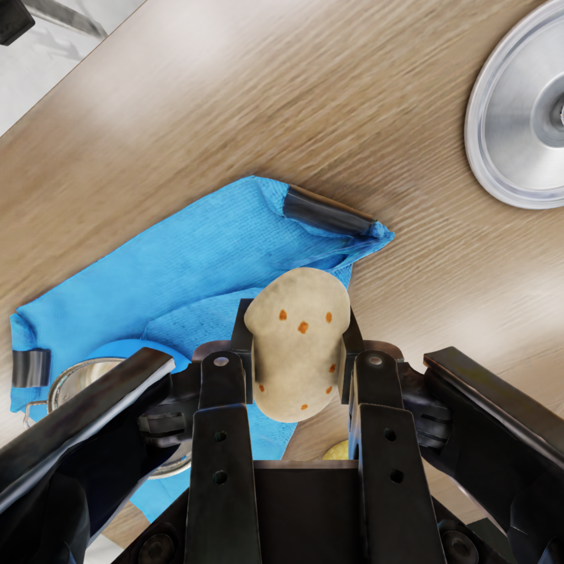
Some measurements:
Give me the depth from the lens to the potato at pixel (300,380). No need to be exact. about 12 centimeters
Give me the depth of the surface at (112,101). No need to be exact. about 18 centimeters
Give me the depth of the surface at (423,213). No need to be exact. about 20 centimeters
